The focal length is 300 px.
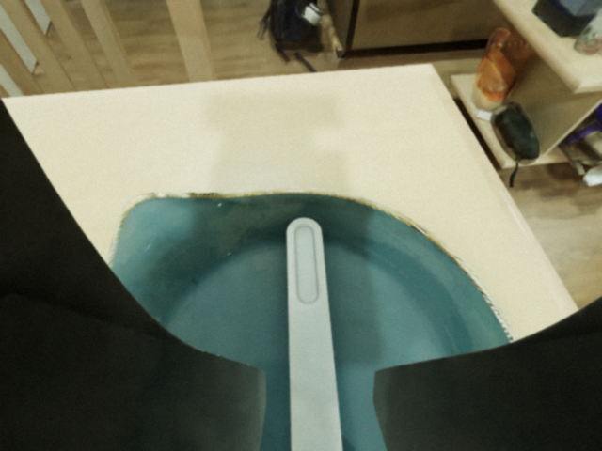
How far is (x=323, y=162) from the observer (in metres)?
0.218

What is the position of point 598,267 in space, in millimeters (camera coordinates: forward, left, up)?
(1020, -996, -140)

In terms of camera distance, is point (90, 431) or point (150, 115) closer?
point (90, 431)

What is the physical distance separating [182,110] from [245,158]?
0.238ft

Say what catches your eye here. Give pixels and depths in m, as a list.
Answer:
- utensil (304, 306): 0.139 m

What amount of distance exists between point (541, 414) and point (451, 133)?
0.241 m

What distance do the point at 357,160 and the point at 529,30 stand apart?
109.9 cm

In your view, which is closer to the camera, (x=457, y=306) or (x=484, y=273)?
(x=457, y=306)

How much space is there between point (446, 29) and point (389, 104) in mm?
1629

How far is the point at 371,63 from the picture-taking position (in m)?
1.529

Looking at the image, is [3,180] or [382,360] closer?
[3,180]

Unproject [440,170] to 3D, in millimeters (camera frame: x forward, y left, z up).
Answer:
(217, -100, 39)

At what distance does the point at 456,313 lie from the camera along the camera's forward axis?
0.147 m

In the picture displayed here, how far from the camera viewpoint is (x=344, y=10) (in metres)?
1.392

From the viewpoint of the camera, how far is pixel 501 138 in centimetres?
108.7

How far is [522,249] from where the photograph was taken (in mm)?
189

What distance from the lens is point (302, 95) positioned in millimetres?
252

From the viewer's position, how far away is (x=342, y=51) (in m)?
1.500
